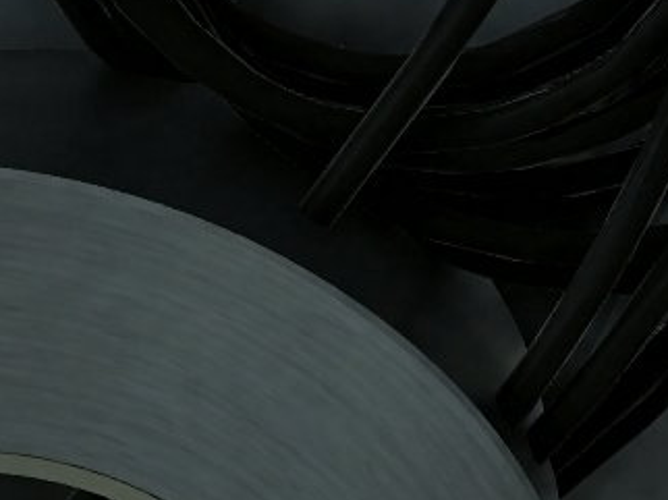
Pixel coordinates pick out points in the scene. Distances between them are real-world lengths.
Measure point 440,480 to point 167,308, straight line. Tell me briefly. ~0.039m
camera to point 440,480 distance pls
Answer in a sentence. That's 0.130m.
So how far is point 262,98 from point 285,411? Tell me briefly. Estimated: 0.039m.
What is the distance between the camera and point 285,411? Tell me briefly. Roughly 0.127m from the viewpoint.
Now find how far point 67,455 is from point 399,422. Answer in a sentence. I get 0.041m.
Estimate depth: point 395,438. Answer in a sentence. I'd estimate 0.128m.
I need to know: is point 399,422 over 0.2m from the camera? no
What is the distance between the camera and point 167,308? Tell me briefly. About 0.122m.
